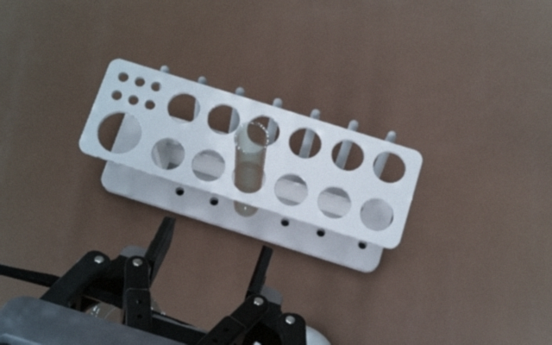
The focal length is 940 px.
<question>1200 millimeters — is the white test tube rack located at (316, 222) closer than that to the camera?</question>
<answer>yep</answer>
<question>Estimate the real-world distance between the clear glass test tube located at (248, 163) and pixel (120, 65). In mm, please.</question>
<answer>135 millimeters</answer>
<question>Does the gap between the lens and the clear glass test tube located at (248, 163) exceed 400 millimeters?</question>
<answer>yep</answer>
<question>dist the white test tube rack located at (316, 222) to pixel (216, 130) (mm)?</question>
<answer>143 millimeters</answer>
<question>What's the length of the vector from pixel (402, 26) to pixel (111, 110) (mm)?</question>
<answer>262 millimeters</answer>
